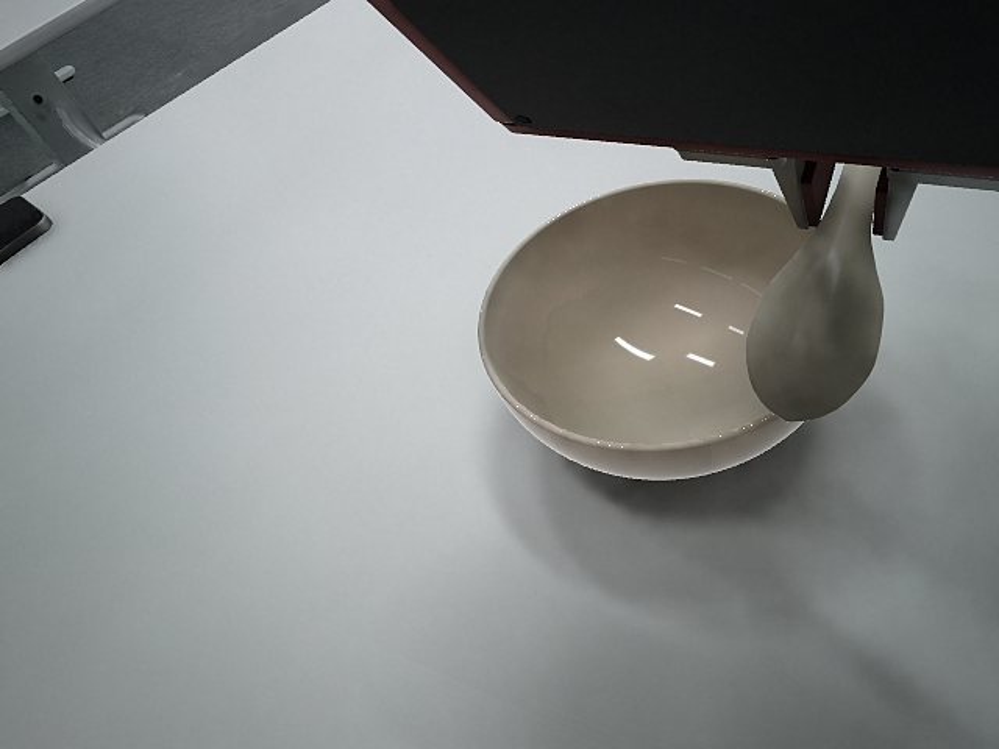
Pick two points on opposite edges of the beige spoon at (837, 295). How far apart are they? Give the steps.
Actual span ≈ 3.2 cm
Endpoints: (782, 268), (883, 319)
Span in pixels = √((883 - 782)² + (319 - 268)²) = 113 px
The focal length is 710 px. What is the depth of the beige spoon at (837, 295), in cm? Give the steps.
Depth = focal length × actual span / span in pixels = 710 × 3.2 / 113 = 20.1 cm
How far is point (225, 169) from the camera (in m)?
0.604
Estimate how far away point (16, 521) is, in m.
0.402
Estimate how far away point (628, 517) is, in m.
0.304
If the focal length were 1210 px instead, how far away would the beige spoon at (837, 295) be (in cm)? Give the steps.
Depth = focal length × actual span / span in pixels = 1210 × 3.2 / 113 = 34.3 cm
